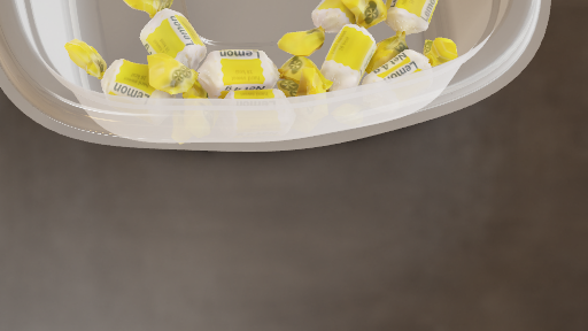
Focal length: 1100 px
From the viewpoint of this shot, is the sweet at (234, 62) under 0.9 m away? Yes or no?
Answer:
yes
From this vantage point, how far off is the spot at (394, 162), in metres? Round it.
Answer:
0.36 m
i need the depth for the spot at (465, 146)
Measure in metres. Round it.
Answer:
0.36 m
